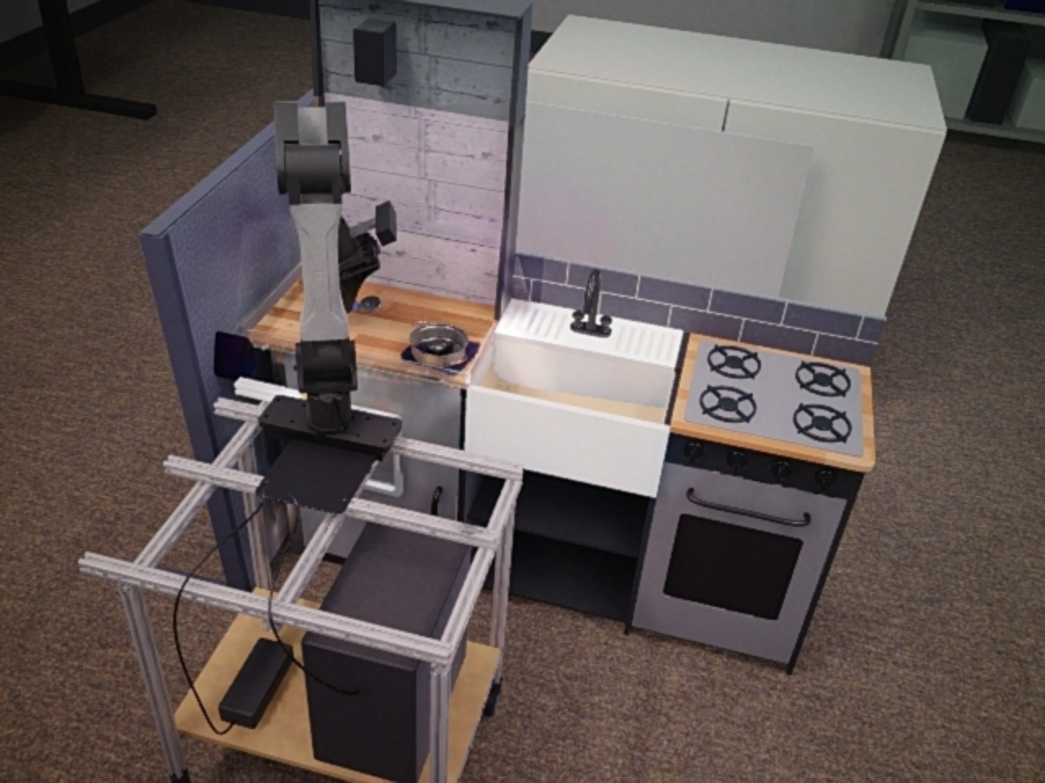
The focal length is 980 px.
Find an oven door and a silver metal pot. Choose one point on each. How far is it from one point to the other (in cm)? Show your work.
Oven door: pixel (760, 584), depth ≈ 166.5 cm
Silver metal pot: pixel (456, 333), depth ≈ 161.6 cm
Difference across the image ≈ 66.8 cm
Depth difference = 166.5 - 161.6 = 4.9 cm
Distance = √(difference across the image² + depth difference²) = √(66.8² + 4.9²) = 67.0 cm
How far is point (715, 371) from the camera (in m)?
1.611
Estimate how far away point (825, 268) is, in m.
2.243
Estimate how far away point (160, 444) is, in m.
2.163
